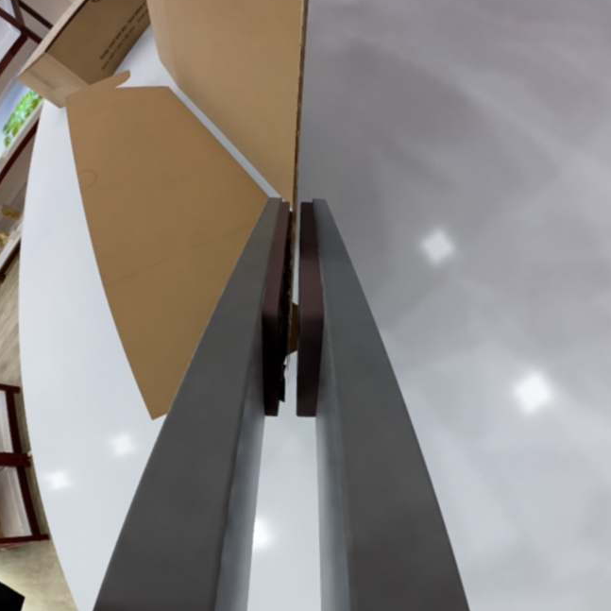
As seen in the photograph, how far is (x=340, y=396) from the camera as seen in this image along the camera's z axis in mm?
32

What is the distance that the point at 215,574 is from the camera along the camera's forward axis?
0.059 feet

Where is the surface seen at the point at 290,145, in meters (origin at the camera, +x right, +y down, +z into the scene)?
(-0.005, -0.058, 0.127)

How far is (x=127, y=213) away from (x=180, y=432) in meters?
0.14

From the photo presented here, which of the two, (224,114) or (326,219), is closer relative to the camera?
(326,219)

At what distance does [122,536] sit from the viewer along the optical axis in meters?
0.02

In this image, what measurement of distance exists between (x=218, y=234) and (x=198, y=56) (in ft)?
0.37

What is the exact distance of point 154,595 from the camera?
0.053ft

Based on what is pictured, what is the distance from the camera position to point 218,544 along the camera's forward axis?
2.0cm

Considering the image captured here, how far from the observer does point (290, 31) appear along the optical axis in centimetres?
9.1

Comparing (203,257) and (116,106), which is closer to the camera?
(203,257)

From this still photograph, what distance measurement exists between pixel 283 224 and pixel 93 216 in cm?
11.4

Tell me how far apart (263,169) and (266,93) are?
0.04 m

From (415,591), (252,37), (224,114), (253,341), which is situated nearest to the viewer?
(415,591)

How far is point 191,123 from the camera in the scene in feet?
0.61

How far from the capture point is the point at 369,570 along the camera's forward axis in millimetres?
19

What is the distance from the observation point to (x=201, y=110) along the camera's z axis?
0.656 feet

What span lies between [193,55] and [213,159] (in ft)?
0.24

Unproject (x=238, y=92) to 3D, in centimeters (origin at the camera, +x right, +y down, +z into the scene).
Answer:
(-2.9, -9.3, 14.3)

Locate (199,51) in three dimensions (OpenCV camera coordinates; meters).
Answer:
(-0.055, -0.133, 0.159)

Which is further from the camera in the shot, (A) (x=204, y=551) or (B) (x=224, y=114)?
(B) (x=224, y=114)

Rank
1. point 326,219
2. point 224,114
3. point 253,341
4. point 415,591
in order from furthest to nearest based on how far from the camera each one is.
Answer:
point 224,114, point 326,219, point 253,341, point 415,591

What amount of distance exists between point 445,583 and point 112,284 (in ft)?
0.43
